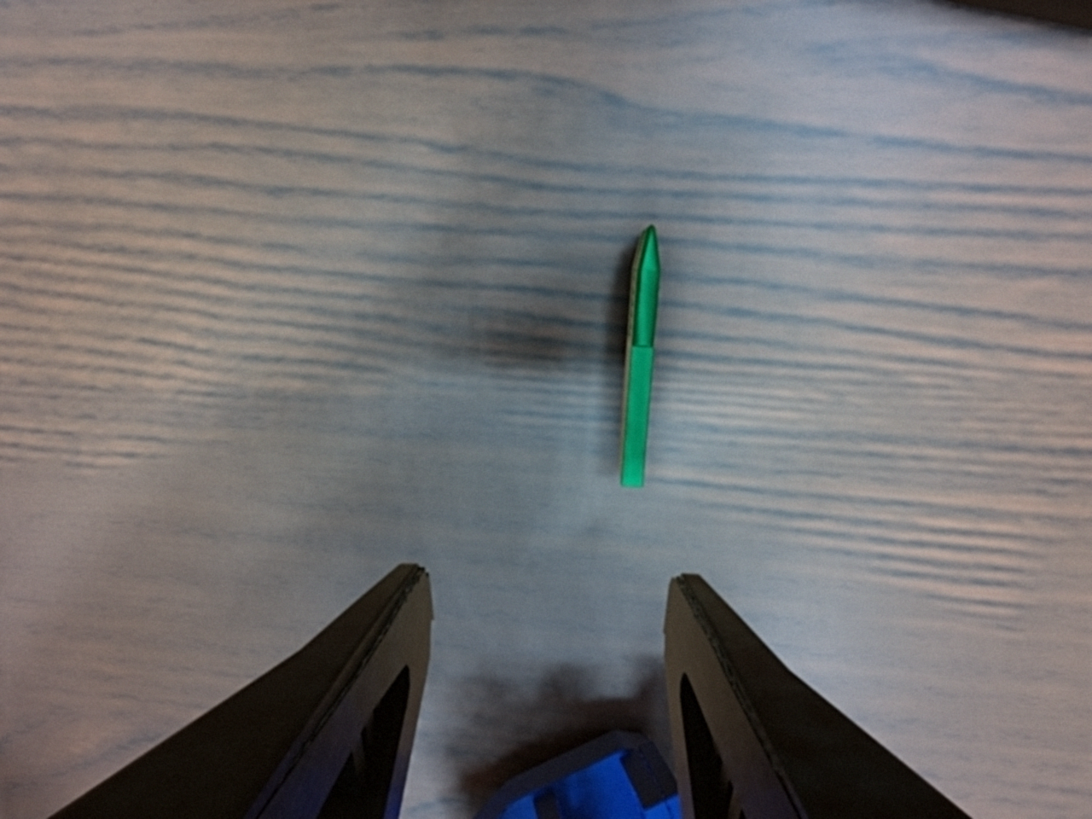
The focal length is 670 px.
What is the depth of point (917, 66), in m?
0.13
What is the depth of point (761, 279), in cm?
13.7
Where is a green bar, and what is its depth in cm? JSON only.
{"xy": [635, 423], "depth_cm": 12.4}
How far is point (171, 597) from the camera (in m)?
0.17
